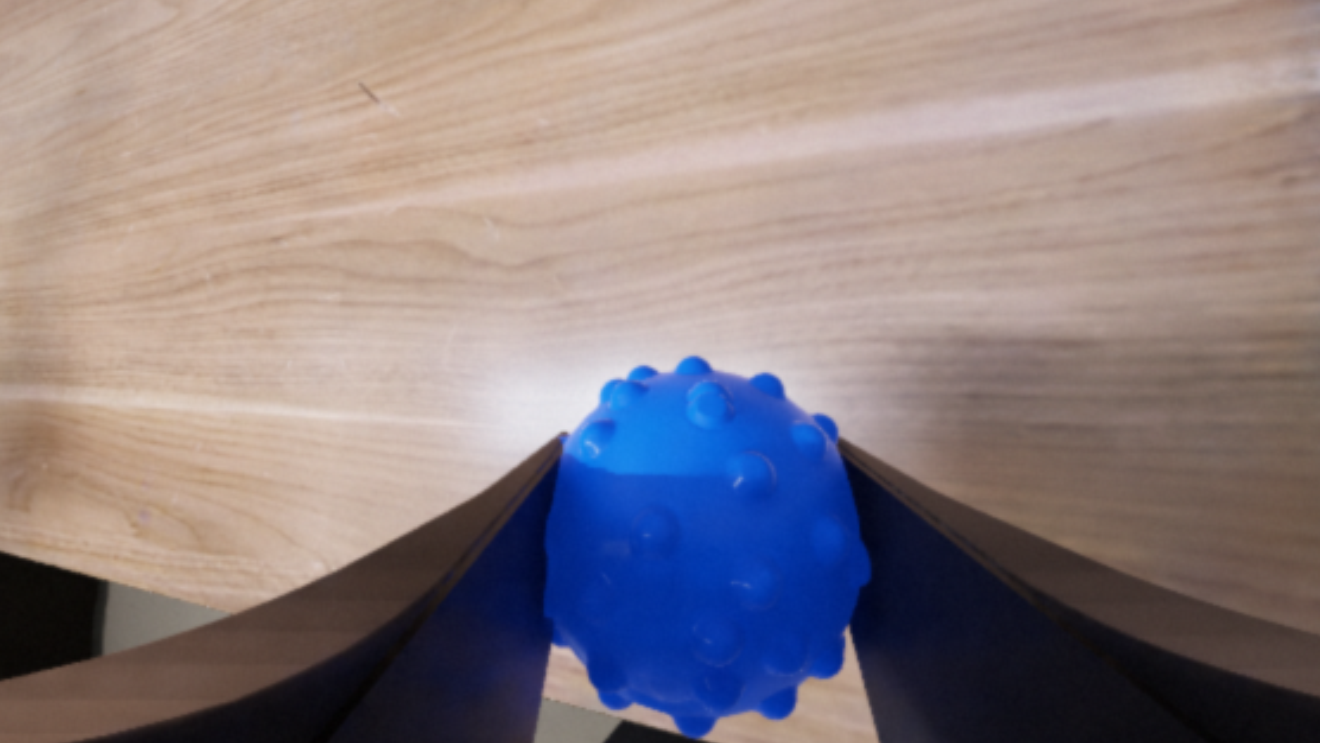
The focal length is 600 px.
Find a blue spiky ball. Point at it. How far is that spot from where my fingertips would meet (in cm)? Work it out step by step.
Where the fingertips would meet: pixel (690, 447), depth ≈ 12.2 cm
Blue spiky ball: pixel (687, 471), depth ≈ 8.7 cm
Ahead = object depth - fingertip depth = 8.7 - 12.2 = -3.5 cm
Right of the fingertips ≈ -0.2 cm
Down from the fingertips ≈ -0.4 cm
Total distance = √(ahead² + right² + down²) = √((-3.5)² + (-0.2)² + (-0.4)²) = 3.5 cm
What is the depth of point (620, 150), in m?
0.252
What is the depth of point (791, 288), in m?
0.218
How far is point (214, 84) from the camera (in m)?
0.370
